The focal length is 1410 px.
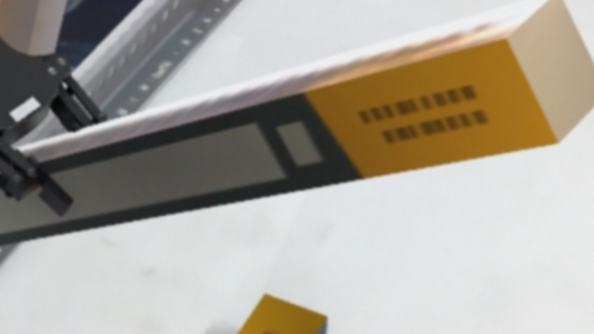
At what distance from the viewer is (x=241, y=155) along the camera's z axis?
0.69m

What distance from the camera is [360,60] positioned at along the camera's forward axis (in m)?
0.64

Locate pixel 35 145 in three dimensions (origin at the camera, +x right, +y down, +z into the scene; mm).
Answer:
(-164, -13, 875)

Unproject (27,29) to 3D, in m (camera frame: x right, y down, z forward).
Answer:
(-0.212, -0.109, 1.100)

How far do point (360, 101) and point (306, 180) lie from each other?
66 millimetres

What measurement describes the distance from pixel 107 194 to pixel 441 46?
265 millimetres

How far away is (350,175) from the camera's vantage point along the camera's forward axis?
25.74 inches

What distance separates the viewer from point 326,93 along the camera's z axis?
2.080 feet

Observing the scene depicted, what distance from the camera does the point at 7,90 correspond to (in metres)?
0.83

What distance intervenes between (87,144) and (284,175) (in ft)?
0.52

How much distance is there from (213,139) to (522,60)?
0.19 metres

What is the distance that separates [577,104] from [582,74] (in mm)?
13

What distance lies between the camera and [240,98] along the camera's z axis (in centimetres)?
69.9

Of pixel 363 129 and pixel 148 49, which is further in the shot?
pixel 148 49

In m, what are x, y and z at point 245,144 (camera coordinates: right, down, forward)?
(-0.025, -0.011, 0.689)

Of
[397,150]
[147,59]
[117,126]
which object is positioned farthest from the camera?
[147,59]

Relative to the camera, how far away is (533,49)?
565mm

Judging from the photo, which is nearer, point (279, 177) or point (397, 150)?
point (397, 150)

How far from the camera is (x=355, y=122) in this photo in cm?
63.3

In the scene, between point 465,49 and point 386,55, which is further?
point 386,55

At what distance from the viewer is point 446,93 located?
590 millimetres

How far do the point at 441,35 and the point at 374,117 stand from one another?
0.152 feet

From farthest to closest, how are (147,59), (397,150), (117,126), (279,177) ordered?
1. (147,59)
2. (117,126)
3. (279,177)
4. (397,150)
